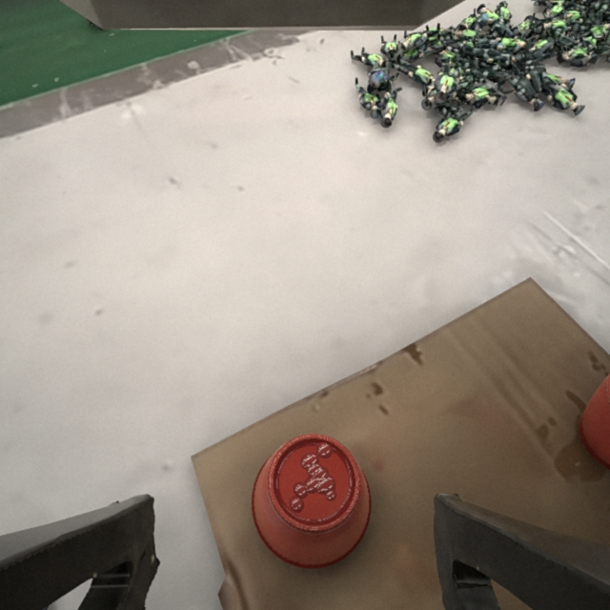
[request] I want to know how far the heap doll seen at 413,71 is from the camera. Report lengths in metres. A rough figure will do. Reply in plain English.
[reply] Depth: 0.27 m.
[request] Quick one: the upturned red cup seen at 311,524 or the surface at 206,71, which is farther out from the camera? Reply in plain English.
[reply] The surface at 206,71 sits farther back.
[request] Give me the direct distance from the upturned red cup seen at 311,524 to the heap doll seen at 413,71. Report lengths in metres. A rough figure will do. Reply in plain English.
[reply] Approximately 0.27 m.
[request] The surface at 206,71 is how far from the surface at 256,193 in metres? A rough figure will do. Reply in plain English.
[reply] I'd say 0.12 m.
[request] Find the real distance, not the image one, between the surface at 311,453 and the surface at 245,76. Report lengths in metres. A rough figure will do. Reply in plain English.
[reply] Roughly 0.25 m in a straight line.
[request] Between the surface at 311,453 and the surface at 438,60, which is at greater depth? Reply in plain English.
[reply] The surface at 438,60, it's more distant.
